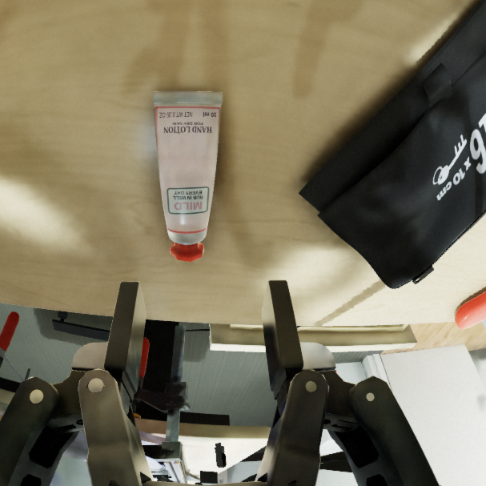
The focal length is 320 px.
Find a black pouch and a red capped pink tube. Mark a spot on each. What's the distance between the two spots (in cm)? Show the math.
Black pouch: at (405, 148), depth ≈ 12.1 cm
Red capped pink tube: at (198, 129), depth ≈ 13.0 cm
Difference across the image ≈ 9.6 cm
Depth difference = 13.0 − 12.1 = 0.9 cm
Straight-line distance = √(difference across the image² + depth difference²) = √(9.6² + 0.9²) = 9.6 cm
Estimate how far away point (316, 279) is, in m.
0.20
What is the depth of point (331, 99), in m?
0.12
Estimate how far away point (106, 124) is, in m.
0.13
